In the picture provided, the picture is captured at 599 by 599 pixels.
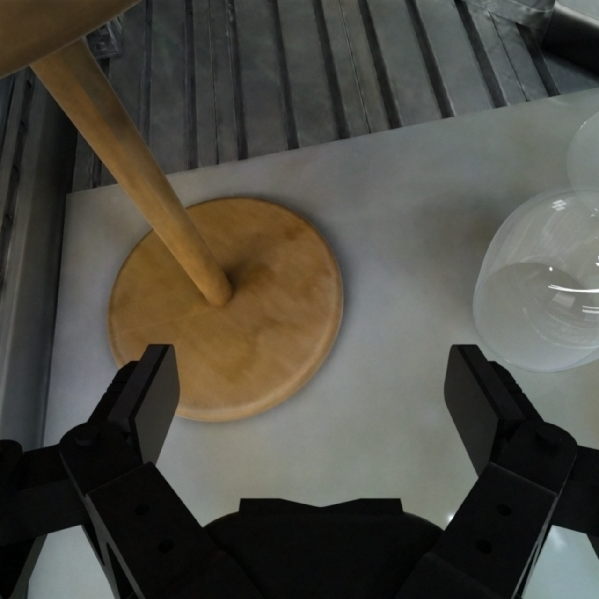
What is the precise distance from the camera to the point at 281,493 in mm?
262

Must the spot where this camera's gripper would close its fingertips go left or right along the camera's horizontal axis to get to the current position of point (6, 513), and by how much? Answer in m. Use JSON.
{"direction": "left", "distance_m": 0.065}

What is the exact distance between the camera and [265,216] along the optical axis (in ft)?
1.050

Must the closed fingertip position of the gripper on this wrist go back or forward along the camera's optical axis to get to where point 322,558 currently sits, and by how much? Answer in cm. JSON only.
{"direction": "back", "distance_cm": 7.5}

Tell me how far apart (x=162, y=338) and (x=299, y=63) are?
0.859ft

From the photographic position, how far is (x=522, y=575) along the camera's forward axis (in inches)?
2.84

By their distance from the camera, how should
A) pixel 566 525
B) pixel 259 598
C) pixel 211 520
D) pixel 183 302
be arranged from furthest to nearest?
pixel 183 302, pixel 211 520, pixel 566 525, pixel 259 598

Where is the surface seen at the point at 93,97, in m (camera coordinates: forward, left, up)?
(0.147, 0.065, 0.064)

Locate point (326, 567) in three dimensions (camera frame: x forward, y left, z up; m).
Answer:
(0.076, -0.004, -0.044)

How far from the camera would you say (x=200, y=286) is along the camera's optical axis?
0.270m

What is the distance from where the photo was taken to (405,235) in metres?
0.317

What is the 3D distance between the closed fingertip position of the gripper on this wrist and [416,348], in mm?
149

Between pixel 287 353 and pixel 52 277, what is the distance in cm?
18.6

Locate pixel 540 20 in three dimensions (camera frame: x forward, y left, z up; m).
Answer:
(0.370, -0.192, 0.222)

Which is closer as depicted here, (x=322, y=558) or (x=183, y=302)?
(x=322, y=558)

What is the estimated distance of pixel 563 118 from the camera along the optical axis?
339 mm

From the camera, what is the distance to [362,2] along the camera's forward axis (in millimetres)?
434

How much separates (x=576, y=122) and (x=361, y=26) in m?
0.195

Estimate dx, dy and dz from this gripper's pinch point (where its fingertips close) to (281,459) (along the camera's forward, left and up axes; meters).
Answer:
(0.116, 0.014, -0.073)

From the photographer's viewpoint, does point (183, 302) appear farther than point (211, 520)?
Yes

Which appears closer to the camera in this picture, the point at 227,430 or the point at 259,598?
the point at 259,598

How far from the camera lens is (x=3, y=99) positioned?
32.4 cm

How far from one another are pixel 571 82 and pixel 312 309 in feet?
0.881

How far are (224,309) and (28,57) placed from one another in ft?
0.773

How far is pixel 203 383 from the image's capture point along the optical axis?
27.8 centimetres

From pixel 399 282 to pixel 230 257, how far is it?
0.370ft

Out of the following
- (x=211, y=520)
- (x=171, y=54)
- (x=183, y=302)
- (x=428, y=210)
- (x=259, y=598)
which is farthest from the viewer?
(x=171, y=54)
